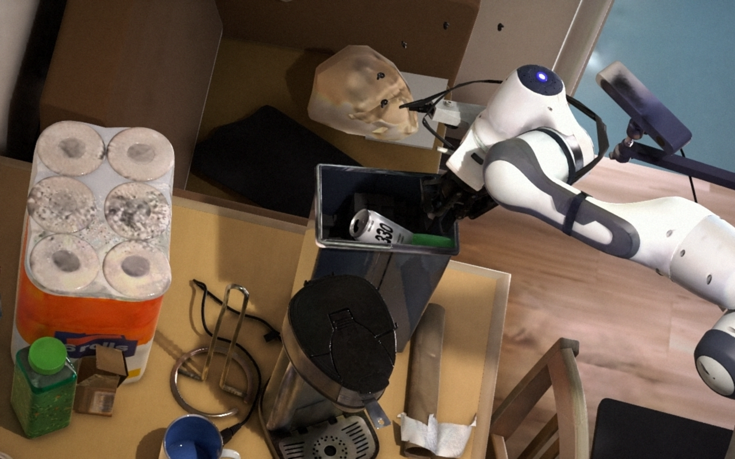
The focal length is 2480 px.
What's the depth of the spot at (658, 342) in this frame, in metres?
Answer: 5.19
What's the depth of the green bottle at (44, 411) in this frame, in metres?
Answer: 3.87
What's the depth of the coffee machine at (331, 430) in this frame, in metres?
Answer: 4.02
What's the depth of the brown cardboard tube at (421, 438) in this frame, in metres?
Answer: 4.01
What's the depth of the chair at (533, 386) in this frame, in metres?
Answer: 4.20
